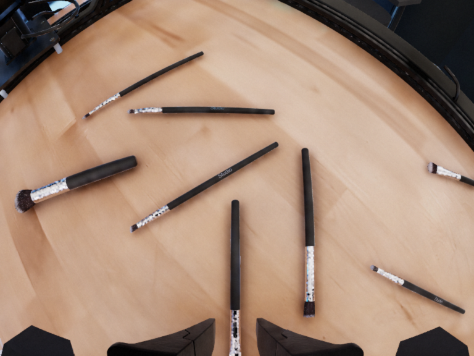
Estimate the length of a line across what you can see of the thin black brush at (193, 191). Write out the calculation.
Physical size ≈ 14.2 cm
Edge pixels: (130, 229), (277, 142)
Apparent size = √((277 − 130)² + (229 − 142)²) = 171 px
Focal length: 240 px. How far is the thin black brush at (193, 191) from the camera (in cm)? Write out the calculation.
Distance = focal length × physical size ÷ apparent size = 240 × 14.2 ÷ 171 = 19.9 cm
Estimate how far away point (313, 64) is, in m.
0.247
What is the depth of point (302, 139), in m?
0.212
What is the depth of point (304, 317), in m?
0.159
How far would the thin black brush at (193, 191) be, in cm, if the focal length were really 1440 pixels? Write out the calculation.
Distance = focal length × physical size ÷ apparent size = 1440 × 14.2 ÷ 171 = 119.6 cm
